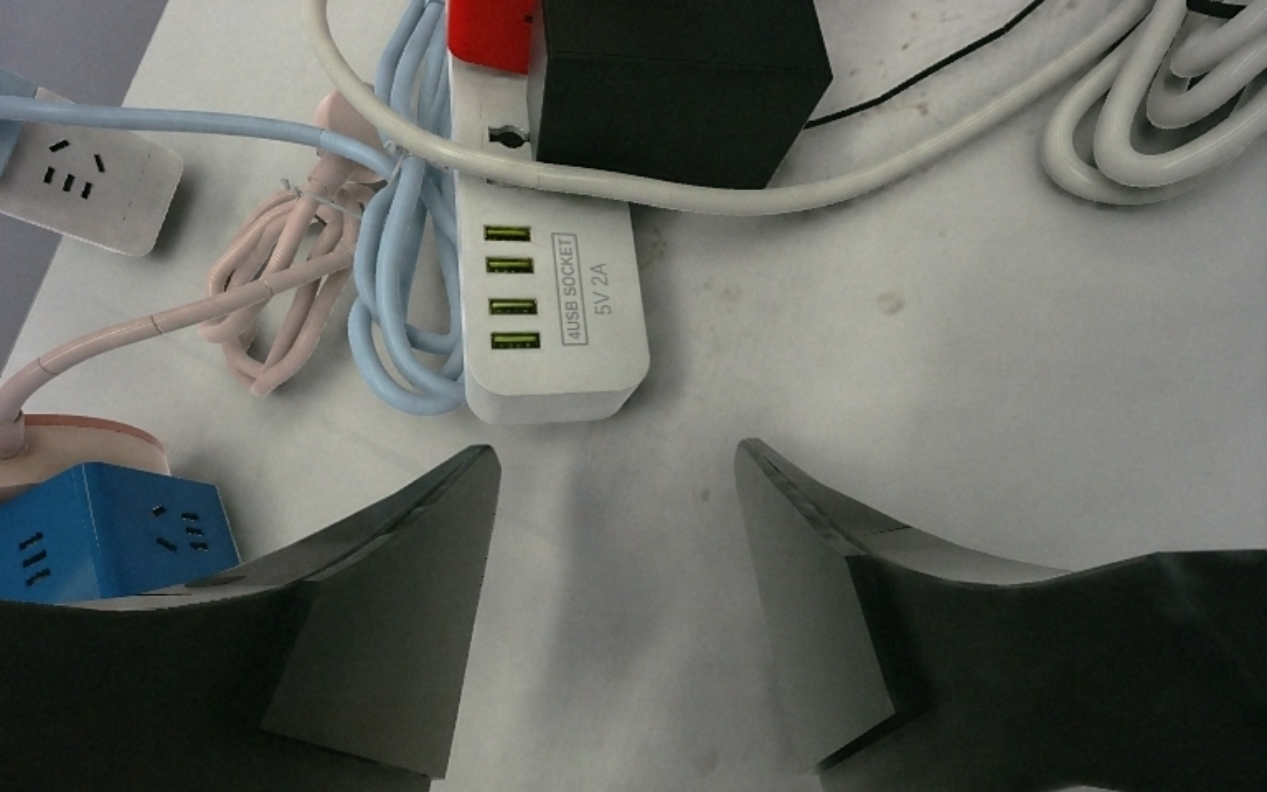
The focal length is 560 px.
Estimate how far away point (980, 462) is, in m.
0.144
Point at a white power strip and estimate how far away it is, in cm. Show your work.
Pixel: (523, 357)
Endpoints: (460, 298), (640, 289)
Apparent size = √((640 - 460)² + (298 - 289)²) = 180 px
Real size ≈ 4.9 cm
Depth = focal length × real size / apparent size = 560 × 4.9 / 180 = 15.2 cm
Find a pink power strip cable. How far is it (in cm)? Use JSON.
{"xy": [146, 325], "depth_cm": 17.6}
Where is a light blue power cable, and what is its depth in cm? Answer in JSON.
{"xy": [22, 113], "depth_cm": 18.0}
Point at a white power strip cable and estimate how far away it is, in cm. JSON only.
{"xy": [372, 104], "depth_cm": 15.3}
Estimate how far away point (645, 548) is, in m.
0.172
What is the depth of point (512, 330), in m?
0.147
